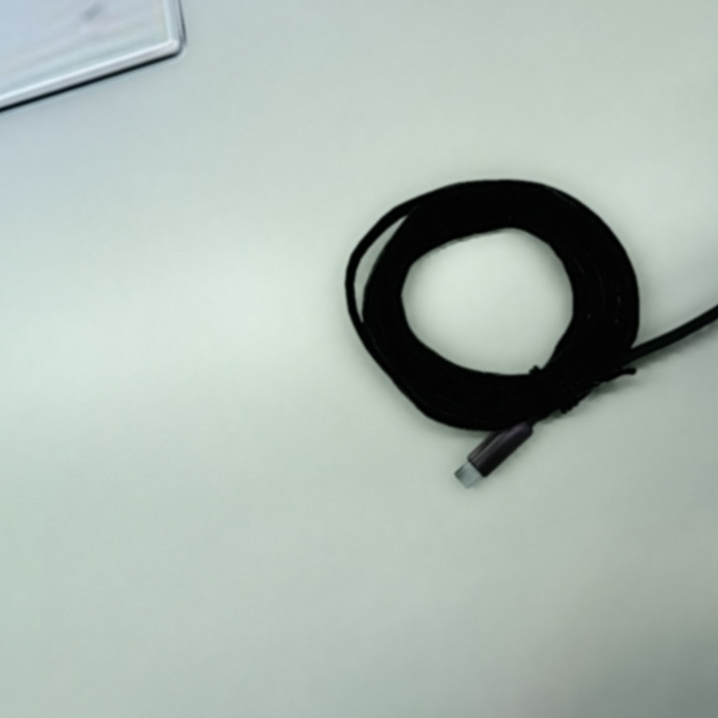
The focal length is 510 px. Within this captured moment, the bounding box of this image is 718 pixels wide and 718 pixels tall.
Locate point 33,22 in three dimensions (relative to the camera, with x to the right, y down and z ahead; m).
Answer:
(-0.155, -0.161, 0.246)

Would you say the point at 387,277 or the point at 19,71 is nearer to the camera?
the point at 387,277

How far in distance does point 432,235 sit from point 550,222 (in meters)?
0.04

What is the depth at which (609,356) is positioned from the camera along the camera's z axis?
0.18 m

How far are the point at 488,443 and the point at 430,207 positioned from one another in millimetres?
92

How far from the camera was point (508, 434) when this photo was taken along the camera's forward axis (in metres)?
0.19

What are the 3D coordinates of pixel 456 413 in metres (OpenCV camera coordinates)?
(0.036, 0.020, 0.186)

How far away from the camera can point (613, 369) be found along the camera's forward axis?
0.18 meters

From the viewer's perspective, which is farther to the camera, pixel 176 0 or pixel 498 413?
pixel 176 0

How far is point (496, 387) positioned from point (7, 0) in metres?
0.29

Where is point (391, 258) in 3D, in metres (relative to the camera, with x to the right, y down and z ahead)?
(0.013, -0.038, 0.195)

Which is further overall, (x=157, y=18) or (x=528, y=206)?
(x=157, y=18)

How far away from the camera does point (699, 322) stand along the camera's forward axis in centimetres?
17.7

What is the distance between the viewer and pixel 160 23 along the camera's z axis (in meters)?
0.23

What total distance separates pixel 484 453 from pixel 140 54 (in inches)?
9.14

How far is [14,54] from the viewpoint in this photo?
24.6 cm

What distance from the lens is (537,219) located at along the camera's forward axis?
0.19 metres

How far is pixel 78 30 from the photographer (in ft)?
0.79

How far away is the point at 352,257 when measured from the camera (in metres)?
0.20

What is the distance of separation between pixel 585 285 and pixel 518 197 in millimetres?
42

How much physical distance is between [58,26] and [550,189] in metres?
0.24
